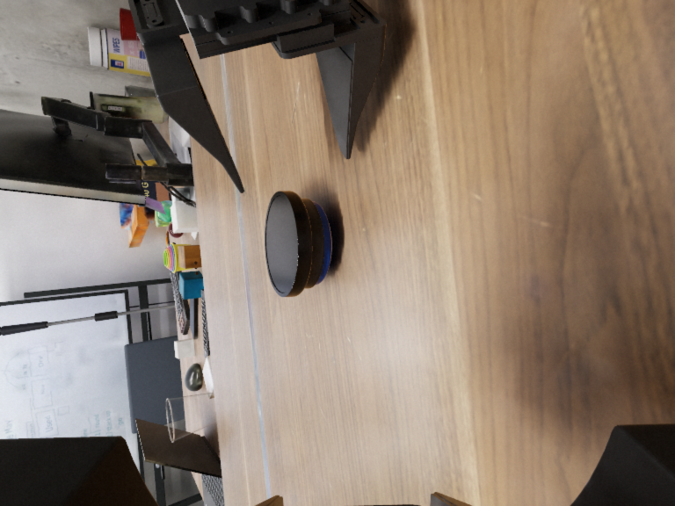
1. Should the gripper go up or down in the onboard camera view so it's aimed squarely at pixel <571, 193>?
up
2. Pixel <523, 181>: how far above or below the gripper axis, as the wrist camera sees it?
0.114 m up
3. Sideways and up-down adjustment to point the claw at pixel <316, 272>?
0.024 m left, then 0.034 m up
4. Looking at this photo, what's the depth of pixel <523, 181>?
~0.171 m
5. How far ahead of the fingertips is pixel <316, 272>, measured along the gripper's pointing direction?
~0.169 m
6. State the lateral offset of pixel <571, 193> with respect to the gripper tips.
0.090 m right
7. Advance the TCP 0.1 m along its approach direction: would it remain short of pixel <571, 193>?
no
